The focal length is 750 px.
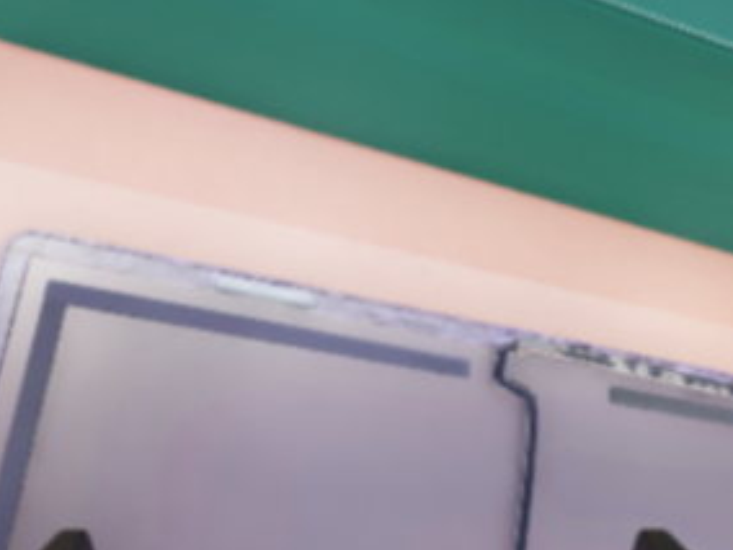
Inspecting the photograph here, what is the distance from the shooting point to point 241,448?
0.17 meters

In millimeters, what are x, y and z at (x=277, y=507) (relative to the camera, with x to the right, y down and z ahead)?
(-20, 53, 171)

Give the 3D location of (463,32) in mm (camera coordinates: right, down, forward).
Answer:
(34, -85, 266)

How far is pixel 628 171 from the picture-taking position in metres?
0.27

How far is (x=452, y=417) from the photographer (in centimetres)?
19.3

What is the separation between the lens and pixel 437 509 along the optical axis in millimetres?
184

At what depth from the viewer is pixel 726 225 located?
11.03 inches

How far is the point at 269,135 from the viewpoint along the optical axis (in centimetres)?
20.4

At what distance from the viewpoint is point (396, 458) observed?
18.5 cm

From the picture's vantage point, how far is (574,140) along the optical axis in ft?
0.88

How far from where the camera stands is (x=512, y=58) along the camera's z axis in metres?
0.27
